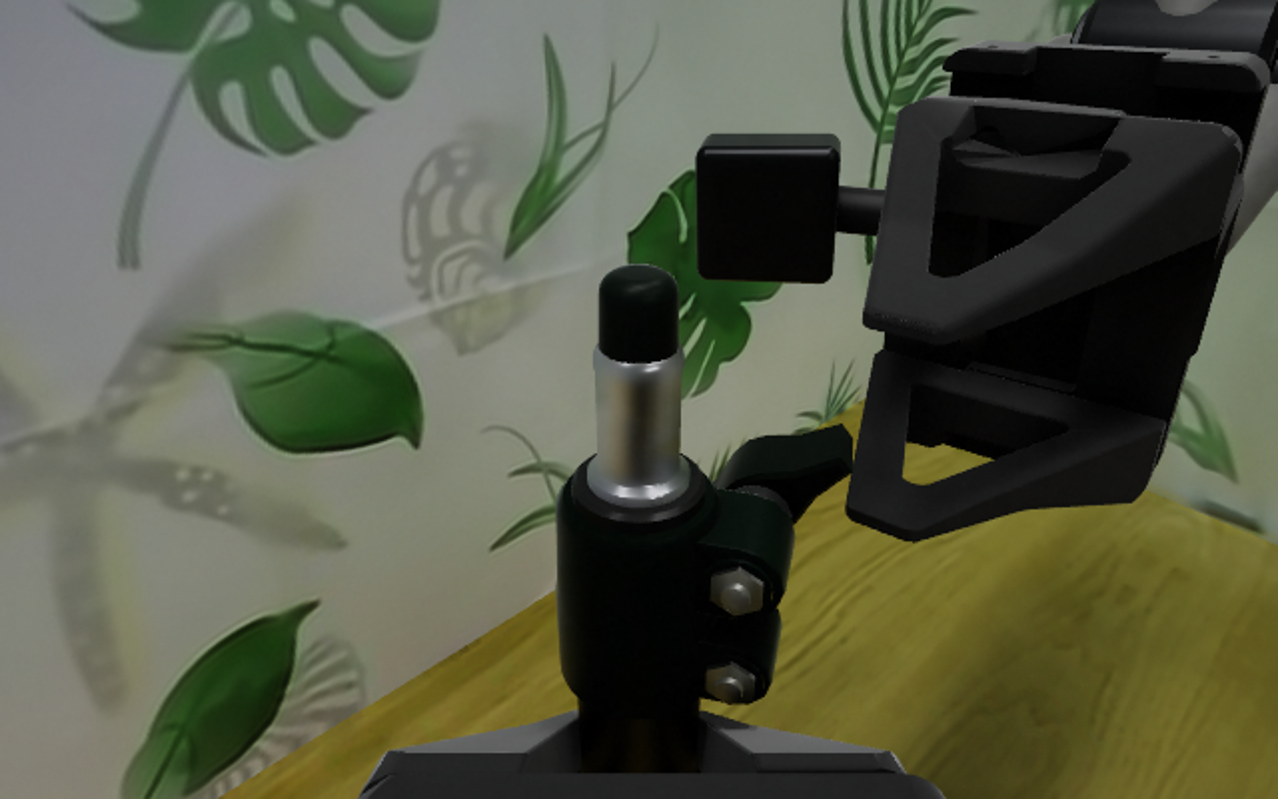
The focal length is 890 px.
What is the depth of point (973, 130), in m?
0.193
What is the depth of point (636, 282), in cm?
11.9
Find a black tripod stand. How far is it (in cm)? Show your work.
Pixel: (675, 614)
Endpoints: (555, 506), (792, 554)
Span in the image = √((792 − 555)² + (554 − 506)²) = 242 px
Real span ≈ 3.7 cm
Depth = focal length × real span / span in the image = 890 × 3.7 / 242 = 13.6 cm
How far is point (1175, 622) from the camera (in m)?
0.518
